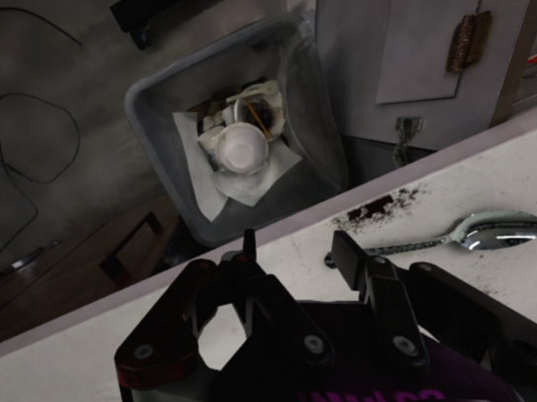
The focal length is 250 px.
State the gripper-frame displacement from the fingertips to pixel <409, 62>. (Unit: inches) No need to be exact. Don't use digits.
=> eight inches right; six inches up; ten inches forward
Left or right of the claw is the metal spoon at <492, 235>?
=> right
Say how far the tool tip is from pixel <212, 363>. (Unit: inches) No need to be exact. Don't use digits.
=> nine inches
